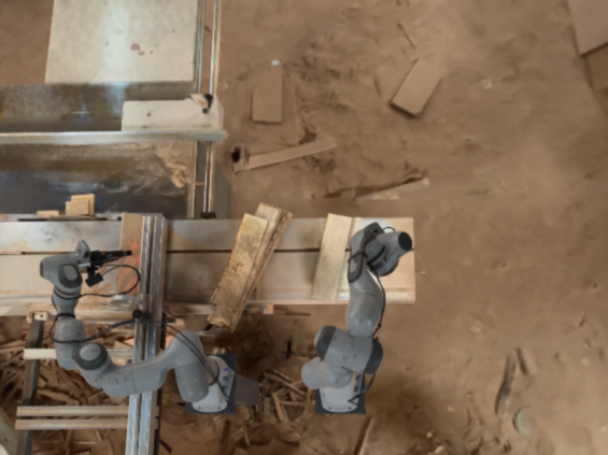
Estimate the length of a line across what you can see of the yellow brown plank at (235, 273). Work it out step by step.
True size ≈ 38.3 cm
Edges: (224, 306), (257, 216)
Size in the image = √((257 - 224)² + (306 - 216)²) = 96 px
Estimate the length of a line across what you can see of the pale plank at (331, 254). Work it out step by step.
True size ≈ 37.0 cm
Edges: (322, 300), (340, 215)
Size in the image = √((340 - 322)² + (300 - 215)²) = 87 px
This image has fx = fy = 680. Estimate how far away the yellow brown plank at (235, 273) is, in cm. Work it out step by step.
Distance from the camera = focal length · true size / size in the image = 680 · 38.3 / 96 = 271.3 cm
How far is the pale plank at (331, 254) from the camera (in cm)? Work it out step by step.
Distance from the camera = focal length · true size / size in the image = 680 · 37.0 / 87 = 289.2 cm
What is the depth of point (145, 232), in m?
2.82
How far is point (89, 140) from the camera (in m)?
2.98
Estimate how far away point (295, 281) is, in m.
2.82
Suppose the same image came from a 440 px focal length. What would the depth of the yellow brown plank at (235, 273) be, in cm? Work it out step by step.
Distance from the camera = focal length · true size / size in the image = 440 · 38.3 / 96 = 175.5 cm
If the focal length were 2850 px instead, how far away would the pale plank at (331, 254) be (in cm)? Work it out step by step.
Distance from the camera = focal length · true size / size in the image = 2850 · 37.0 / 87 = 1212.1 cm
